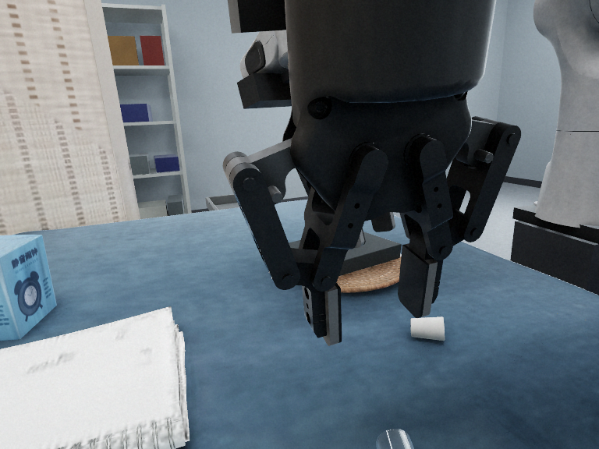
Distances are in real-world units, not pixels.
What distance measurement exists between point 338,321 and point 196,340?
0.657 feet

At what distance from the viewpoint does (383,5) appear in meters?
0.11

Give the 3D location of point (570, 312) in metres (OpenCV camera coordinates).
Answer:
(0.260, 0.084, 0.360)

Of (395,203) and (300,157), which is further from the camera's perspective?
(395,203)

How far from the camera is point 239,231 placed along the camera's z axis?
2.197 ft

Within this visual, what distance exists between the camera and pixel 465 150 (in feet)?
0.59

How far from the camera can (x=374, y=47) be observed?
0.11 metres

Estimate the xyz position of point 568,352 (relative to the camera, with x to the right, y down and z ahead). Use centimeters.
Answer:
(21.5, 10.3, 30.1)

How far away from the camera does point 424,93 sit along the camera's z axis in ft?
0.40

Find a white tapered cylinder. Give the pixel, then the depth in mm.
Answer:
(423,327), 321 mm

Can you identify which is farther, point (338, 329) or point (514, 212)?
point (514, 212)

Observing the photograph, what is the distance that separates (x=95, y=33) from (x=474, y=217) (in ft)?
2.69

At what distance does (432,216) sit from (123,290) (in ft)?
1.32

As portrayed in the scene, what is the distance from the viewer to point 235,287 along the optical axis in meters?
0.45

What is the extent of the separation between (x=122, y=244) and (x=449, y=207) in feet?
1.93

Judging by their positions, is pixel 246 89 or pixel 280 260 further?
pixel 246 89

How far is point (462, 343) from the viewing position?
31.9 centimetres

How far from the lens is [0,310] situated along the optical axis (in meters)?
0.34
